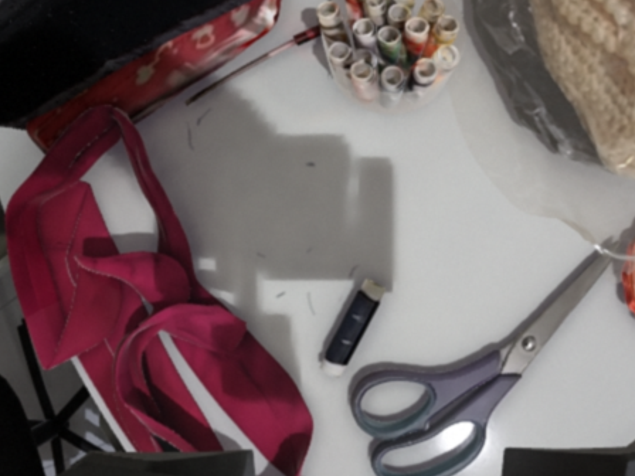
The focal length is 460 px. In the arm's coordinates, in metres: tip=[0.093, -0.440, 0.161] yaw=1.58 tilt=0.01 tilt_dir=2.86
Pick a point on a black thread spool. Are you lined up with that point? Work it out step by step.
Black thread spool: at (343, 353)
Going straight down, the gripper lands at: (372, 383)
Gap right in the picture ≈ -0.017 m
Gap up in the picture ≈ 0.019 m
Picture right, in the arm's axes = (cos(yaw), sin(yaw)) = (cos(1.58), sin(1.58)) = (-0.009, 1.000)
Picture up, in the arm's axes = (-sin(yaw), cos(yaw)) = (-1.000, -0.009)
Move = gap right · picture right + gap up · picture up = -0.017 · (-0.009, 1.000) + 0.019 · (-1.000, -0.009) = (-0.019, -0.017) m
New position = tip + move = (0.093, -0.440) + (-0.019, -0.017) = (0.074, -0.457) m
Length of the move = √((-0.019)² + (-0.017)²) = 0.025 m
Lined up (within 0.02 m)? 0.025 ≥ 0.02, so no
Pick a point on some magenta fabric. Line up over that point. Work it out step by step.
Magenta fabric: at (54, 261)
Going straight down, the gripper lands at: (372, 383)
Gap right in the picture ≈ -0.225 m
Gap up in the picture ≈ 0.075 m
Picture right, in the arm's axes = (cos(yaw), sin(yaw)) = (cos(1.58), sin(1.58)) = (-0.009, 1.000)
Picture up, in the arm's axes = (-sin(yaw), cos(yaw)) = (-1.000, -0.009)
Move = gap right · picture right + gap up · picture up = -0.225 · (-0.009, 1.000) + 0.075 · (-1.000, -0.009) = (-0.073, -0.226) m
New position = tip + move = (0.093, -0.440) + (-0.073, -0.226) = (0.020, -0.666) m
Length of the move = √((-0.073)² + (-0.226)²) = 0.237 m
Already lined up (within 0.02 m)? 0.237 ≥ 0.02, so no
